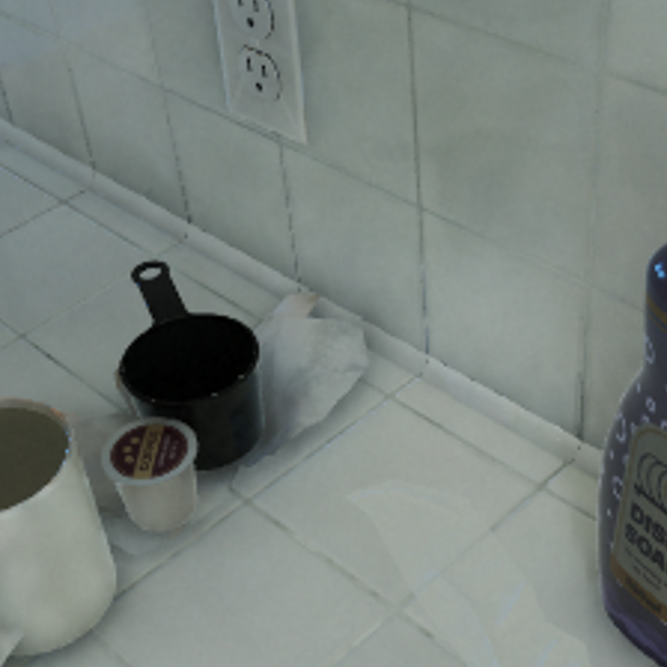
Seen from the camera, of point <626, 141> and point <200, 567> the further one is point <200, 567>.
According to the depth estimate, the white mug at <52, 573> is 57.3 cm from the camera.
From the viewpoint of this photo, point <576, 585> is 60.8 cm away.
